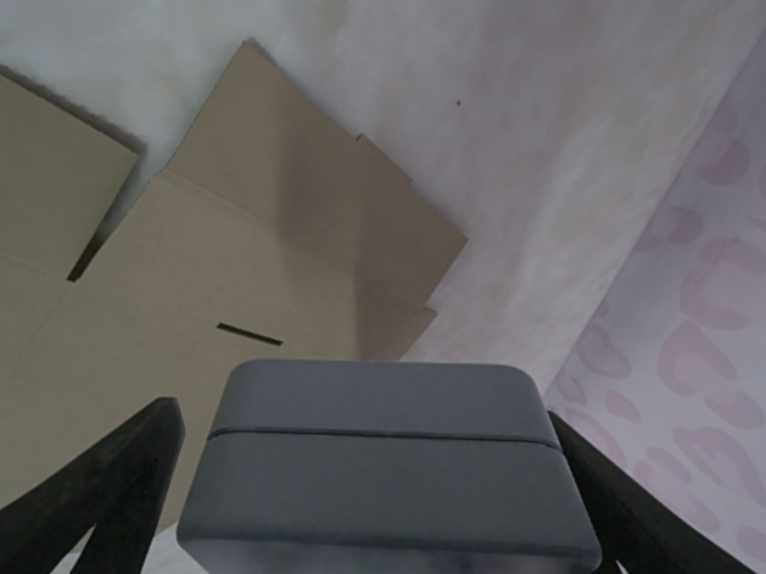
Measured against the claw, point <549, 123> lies right.
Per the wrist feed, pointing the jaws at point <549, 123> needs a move up.
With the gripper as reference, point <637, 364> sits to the right.
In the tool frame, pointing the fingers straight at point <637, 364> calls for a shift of 26.8 cm to the right and 17.7 cm down.
